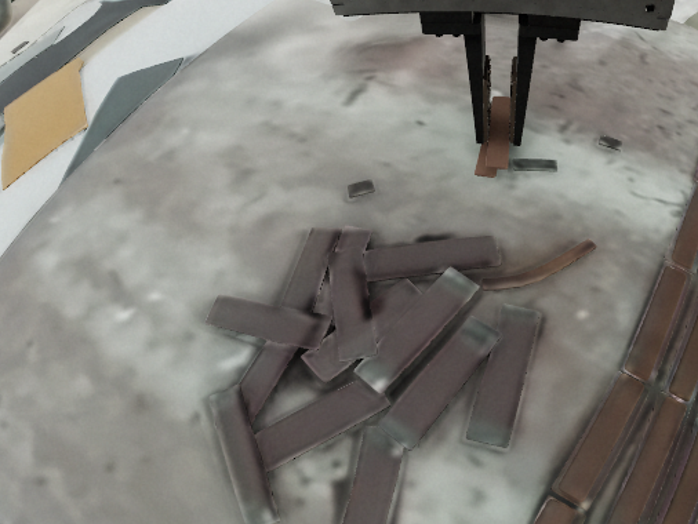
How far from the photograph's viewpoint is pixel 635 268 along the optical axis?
21.3 centimetres

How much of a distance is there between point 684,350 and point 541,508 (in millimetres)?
99

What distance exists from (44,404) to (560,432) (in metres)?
0.283

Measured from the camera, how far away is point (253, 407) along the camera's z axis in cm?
21.4

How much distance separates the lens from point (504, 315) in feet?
0.699

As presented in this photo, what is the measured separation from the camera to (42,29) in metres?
0.704

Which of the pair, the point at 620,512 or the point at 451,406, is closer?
the point at 620,512

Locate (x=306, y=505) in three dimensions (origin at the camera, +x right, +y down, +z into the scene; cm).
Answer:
(-2.0, 10.1, 18.8)

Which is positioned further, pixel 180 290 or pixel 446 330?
pixel 180 290

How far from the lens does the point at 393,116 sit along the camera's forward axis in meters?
0.308

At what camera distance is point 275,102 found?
13.63 inches

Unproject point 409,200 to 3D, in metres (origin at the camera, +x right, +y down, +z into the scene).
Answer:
(0.032, -0.034, 0.265)

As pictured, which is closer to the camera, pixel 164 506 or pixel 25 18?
pixel 164 506

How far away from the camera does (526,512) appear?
0.166 m

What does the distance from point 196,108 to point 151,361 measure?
21.5 cm

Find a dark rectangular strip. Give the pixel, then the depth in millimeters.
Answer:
[498,399], 192 millimeters

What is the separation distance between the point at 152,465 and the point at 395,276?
0.153 m

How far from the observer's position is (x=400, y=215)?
0.855ft
